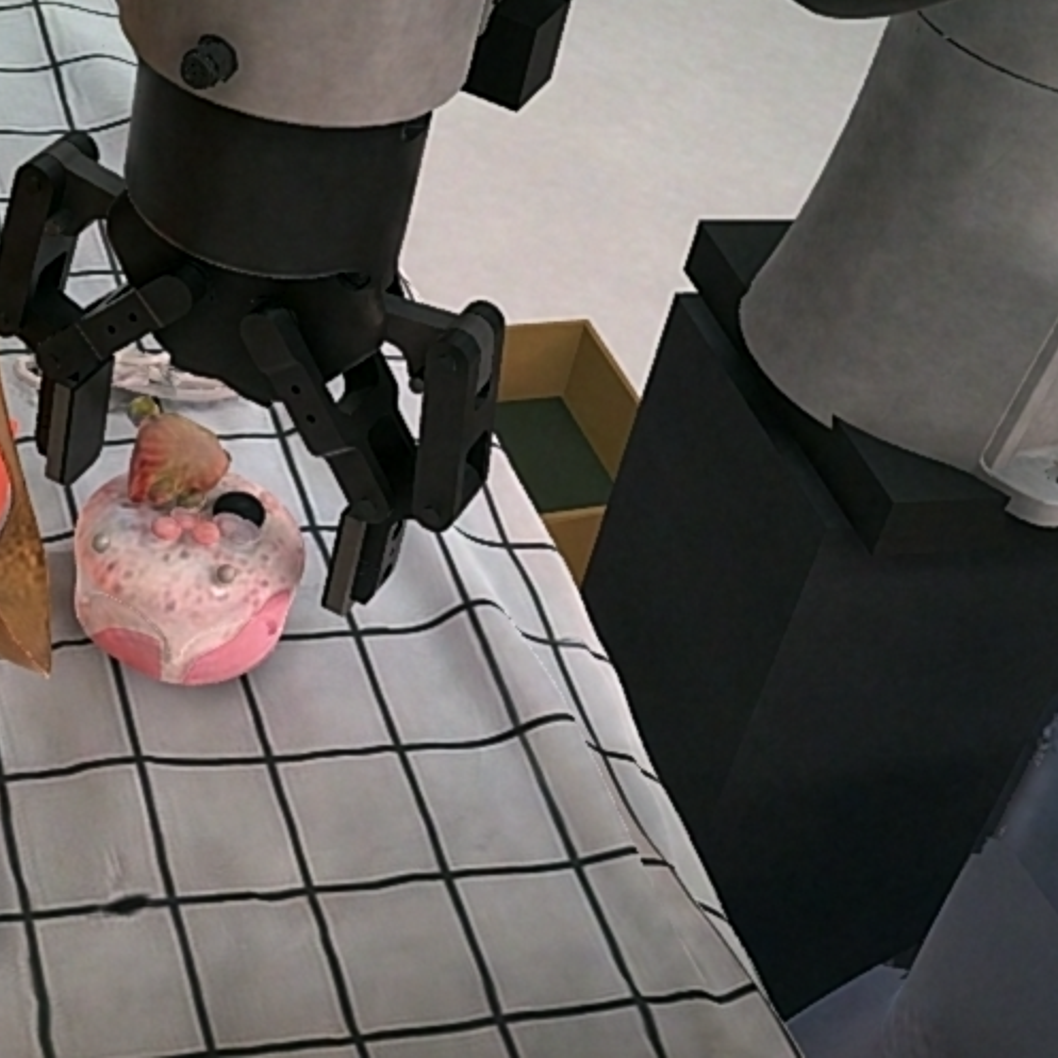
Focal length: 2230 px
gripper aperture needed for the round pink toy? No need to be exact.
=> 3 in
